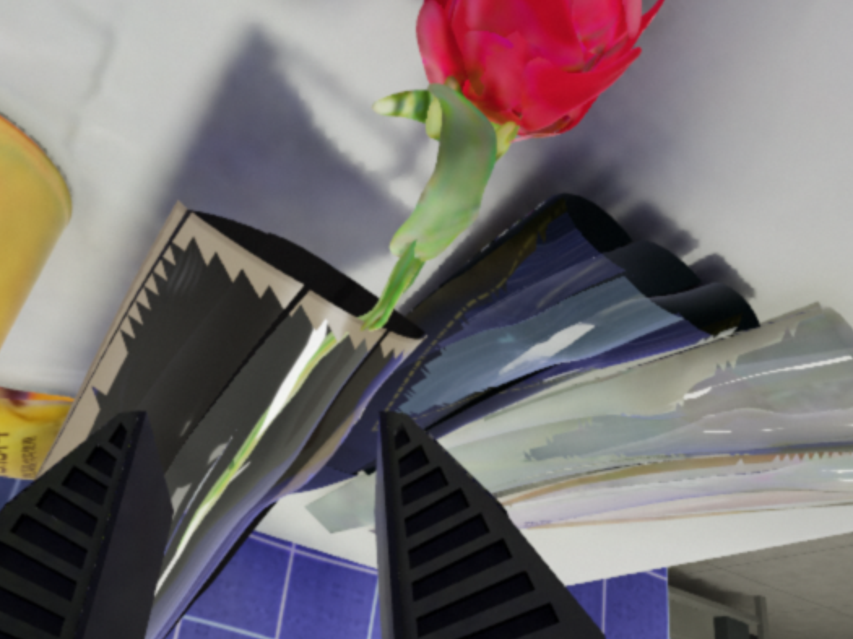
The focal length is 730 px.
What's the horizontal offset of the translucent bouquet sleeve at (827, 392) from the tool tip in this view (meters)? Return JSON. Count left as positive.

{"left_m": -0.209}

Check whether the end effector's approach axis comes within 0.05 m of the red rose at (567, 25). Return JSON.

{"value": false}

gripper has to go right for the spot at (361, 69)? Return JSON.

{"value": true}

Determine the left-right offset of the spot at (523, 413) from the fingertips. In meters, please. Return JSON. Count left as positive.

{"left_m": -0.110}

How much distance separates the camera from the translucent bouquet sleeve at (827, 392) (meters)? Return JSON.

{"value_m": 0.296}

